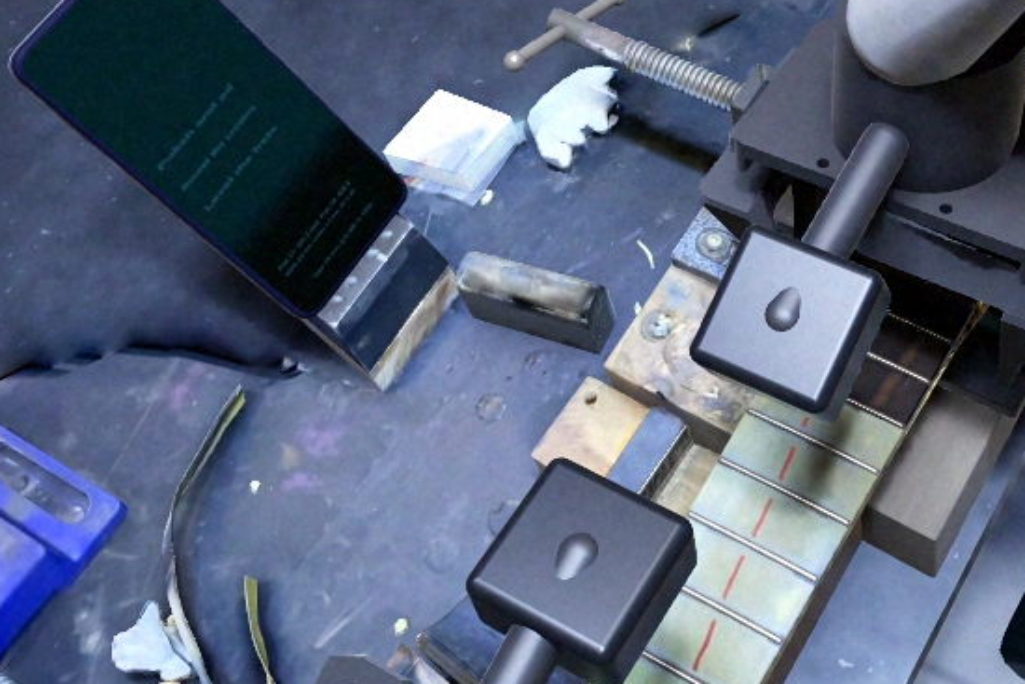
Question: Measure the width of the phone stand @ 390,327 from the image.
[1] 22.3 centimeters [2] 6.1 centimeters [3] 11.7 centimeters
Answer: 2

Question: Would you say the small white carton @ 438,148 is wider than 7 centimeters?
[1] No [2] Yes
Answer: 1

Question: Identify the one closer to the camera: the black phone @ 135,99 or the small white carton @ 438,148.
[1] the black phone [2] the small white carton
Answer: 1

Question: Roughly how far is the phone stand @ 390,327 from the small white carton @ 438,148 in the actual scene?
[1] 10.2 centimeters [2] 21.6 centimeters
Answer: 1

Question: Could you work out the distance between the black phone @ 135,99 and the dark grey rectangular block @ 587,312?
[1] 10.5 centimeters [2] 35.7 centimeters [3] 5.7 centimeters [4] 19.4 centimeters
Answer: 4

